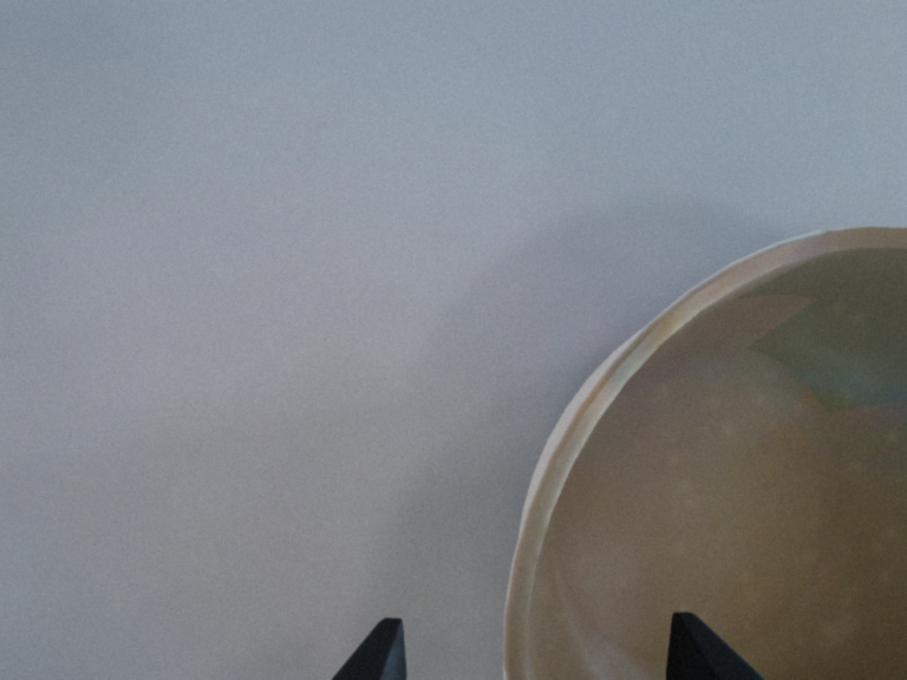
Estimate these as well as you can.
pointing at the spot at pixel (684, 411): required horizontal and vertical move Move 1.3in to the right and 0.5in up to align with the spot at pixel (684, 411).
how much further forward from the fingertips to the spot at pixel (684, 411) 2.1in forward.
Measured only along the gripper's pointing direction, how far away from the fingertips is the spot at pixel (575, 542)? About 1.5in.
sideways move needed to align with the spot at pixel (575, 542)? From here, 0.4in to the right.
how far forward along the gripper's pointing direction is the spot at pixel (638, 492) relative to the finger tips That'd be 1.8in.
